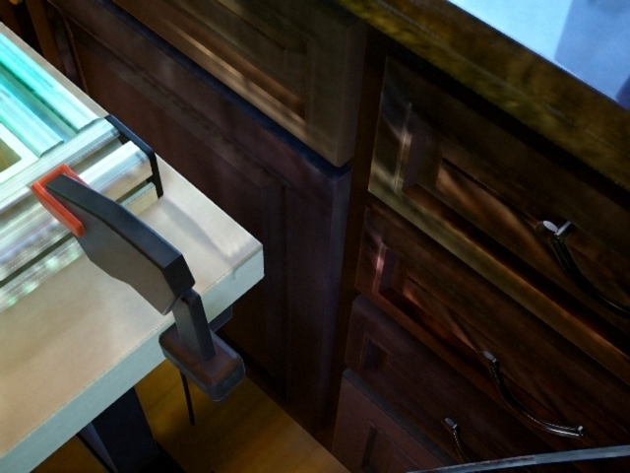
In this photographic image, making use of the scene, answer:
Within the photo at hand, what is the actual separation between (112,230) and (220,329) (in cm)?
77.5

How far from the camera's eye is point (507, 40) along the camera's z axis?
1.292 ft

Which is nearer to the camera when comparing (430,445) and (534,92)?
(534,92)

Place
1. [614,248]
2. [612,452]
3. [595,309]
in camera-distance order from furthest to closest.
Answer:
1. [595,309]
2. [612,452]
3. [614,248]

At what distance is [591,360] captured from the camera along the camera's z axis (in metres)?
0.528

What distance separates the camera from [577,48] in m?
0.391

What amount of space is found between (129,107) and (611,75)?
54.3 centimetres

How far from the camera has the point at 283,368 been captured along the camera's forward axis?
0.998 metres

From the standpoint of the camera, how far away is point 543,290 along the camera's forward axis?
50.2cm

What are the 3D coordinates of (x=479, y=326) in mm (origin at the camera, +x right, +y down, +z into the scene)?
(122, 67, 591)

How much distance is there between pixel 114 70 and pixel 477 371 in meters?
0.447

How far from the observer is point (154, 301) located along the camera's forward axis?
1.157 ft

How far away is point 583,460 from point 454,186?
0.800ft

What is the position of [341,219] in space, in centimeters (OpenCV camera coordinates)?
(2.2, -1.4, 65.8)

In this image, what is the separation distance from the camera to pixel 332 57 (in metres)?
0.507

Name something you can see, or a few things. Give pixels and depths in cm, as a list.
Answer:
- long grey strip (582, 453): 47.6 cm

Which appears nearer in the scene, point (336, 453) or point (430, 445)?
point (430, 445)

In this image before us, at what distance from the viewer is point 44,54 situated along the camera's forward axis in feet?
2.914
